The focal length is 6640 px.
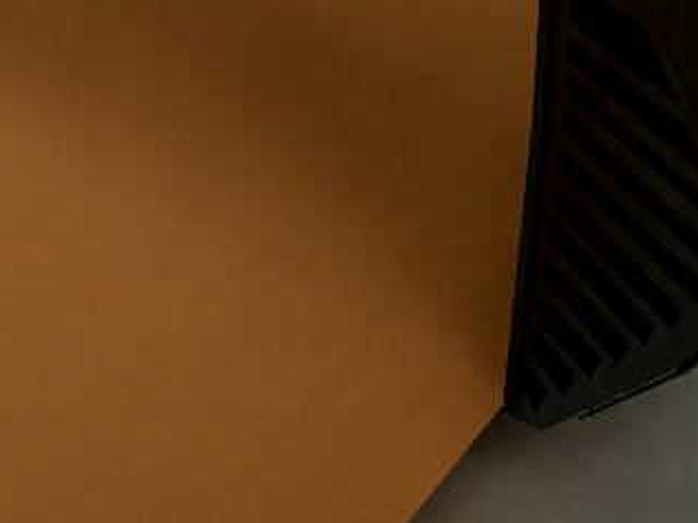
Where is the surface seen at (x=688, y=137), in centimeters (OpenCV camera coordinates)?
(2.7, -1.0, 52.2)

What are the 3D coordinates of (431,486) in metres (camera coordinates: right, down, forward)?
(0.007, 0.019, 0.554)

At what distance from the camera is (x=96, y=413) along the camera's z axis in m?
0.562

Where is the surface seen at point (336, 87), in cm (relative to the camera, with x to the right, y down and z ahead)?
(-0.1, -1.5, 58.6)

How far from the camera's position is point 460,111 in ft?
1.913

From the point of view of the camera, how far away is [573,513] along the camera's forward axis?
570 millimetres

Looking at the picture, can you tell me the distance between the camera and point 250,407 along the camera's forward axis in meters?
0.561

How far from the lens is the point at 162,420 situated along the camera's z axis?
1.839ft

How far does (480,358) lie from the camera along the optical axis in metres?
0.563

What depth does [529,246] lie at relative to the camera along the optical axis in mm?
543

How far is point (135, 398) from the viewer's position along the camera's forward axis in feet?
1.845

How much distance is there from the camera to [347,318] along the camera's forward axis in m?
0.567
